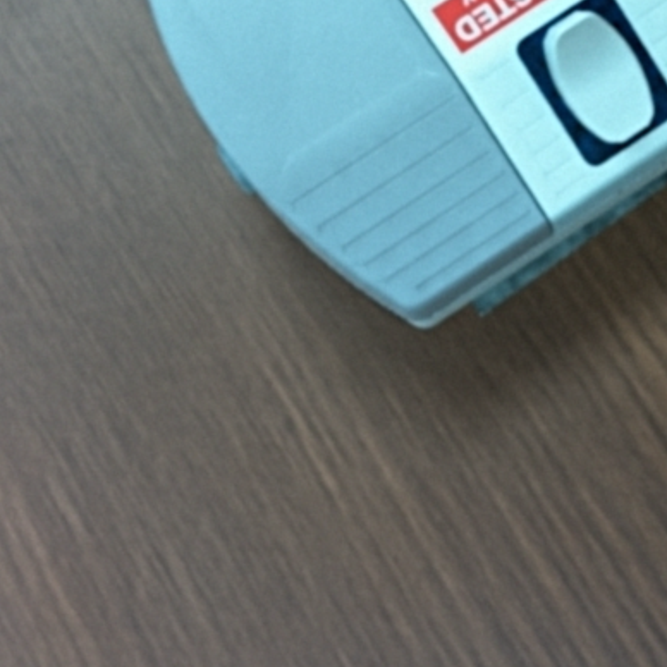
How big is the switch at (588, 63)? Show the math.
True span ≈ 1.8 cm
Edge pixels: (560, 20), (635, 132)
Span in pixels = √((635 - 560)² + (132 - 20)²) = 135 px
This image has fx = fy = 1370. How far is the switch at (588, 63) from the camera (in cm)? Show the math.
Distance = focal length · true span / span in pixels = 1370 · 1.8 / 135 = 18.3 cm
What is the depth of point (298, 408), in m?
0.202
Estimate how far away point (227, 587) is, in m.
0.197
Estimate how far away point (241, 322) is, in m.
0.206
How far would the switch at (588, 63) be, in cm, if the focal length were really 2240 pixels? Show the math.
Distance = focal length · true span / span in pixels = 2240 · 1.8 / 135 = 29.9 cm
